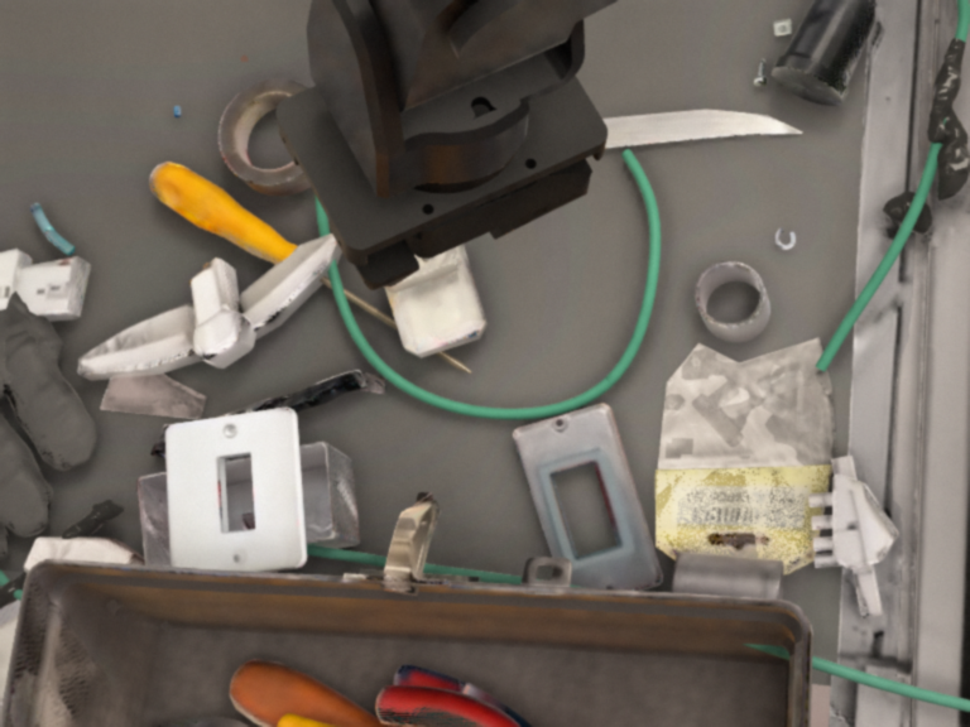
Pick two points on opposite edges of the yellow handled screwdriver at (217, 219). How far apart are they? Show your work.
Physical size ≈ 2.0 cm
Edges: (209, 231), (232, 198)
Size in pixels = √((232 - 209)² + (231 - 198)²) = 40 px
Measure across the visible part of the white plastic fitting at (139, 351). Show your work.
Physical size ≈ 2.5 cm
Edges: (130, 325), (146, 372)
Size in pixels = √((146 - 130)² + (372 - 325)²) = 50 px
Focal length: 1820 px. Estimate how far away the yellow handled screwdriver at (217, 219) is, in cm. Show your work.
Distance from the camera = focal length · physical size / size in pixels = 1820 · 2.0 / 40 = 91.0 cm
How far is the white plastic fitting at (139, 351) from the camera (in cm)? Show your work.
Distance from the camera = focal length · physical size / size in pixels = 1820 · 2.5 / 50 = 91.0 cm
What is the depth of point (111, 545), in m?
0.881
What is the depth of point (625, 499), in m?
0.841
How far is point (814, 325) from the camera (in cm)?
84.5
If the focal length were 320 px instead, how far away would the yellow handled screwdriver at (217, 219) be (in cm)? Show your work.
Distance from the camera = focal length · physical size / size in pixels = 320 · 2.0 / 40 = 16.0 cm
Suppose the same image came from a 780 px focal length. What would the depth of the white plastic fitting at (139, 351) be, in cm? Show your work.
Distance from the camera = focal length · physical size / size in pixels = 780 · 2.5 / 50 = 39.0 cm
